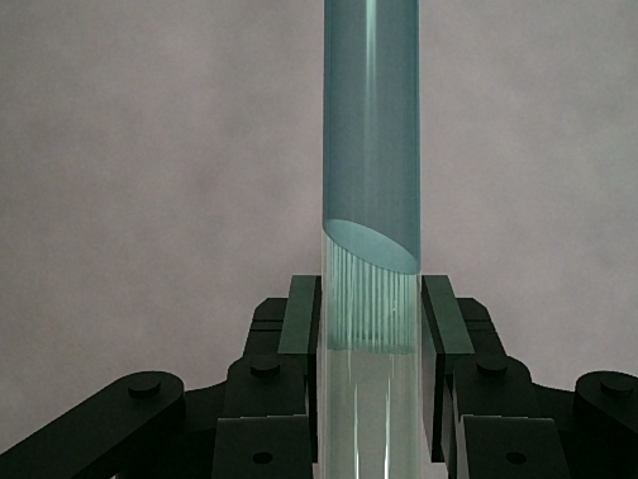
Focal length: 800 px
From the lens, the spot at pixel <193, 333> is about 22 centimeters away.
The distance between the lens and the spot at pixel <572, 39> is 22 centimeters.
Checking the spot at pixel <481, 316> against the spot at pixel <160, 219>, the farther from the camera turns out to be the spot at pixel <160, 219>.
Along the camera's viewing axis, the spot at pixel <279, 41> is 22 centimeters out.
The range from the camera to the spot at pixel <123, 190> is 22 centimeters.
